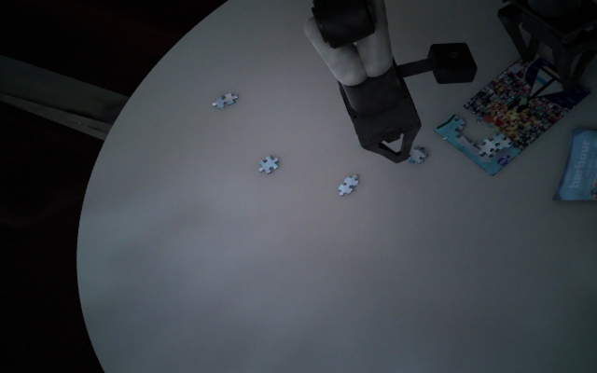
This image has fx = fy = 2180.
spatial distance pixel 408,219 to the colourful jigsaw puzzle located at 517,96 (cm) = 19
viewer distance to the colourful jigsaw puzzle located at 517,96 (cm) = 241
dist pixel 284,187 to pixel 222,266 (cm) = 12
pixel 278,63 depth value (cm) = 254
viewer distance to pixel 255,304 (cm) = 234
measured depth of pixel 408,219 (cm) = 235
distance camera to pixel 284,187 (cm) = 243
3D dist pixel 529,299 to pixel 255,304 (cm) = 30
